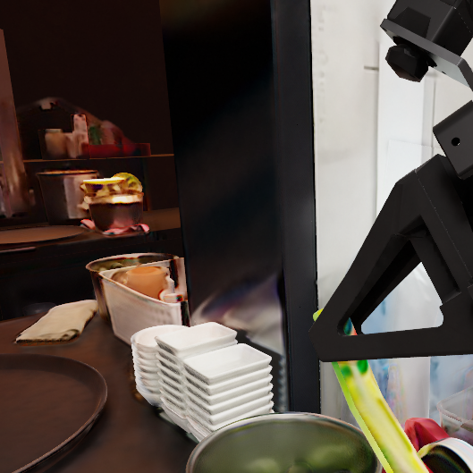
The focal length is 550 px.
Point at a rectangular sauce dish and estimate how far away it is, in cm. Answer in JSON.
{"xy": [206, 333], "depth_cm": 65.1}
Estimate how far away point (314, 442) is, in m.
0.522
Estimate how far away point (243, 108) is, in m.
0.535
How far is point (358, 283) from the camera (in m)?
0.210
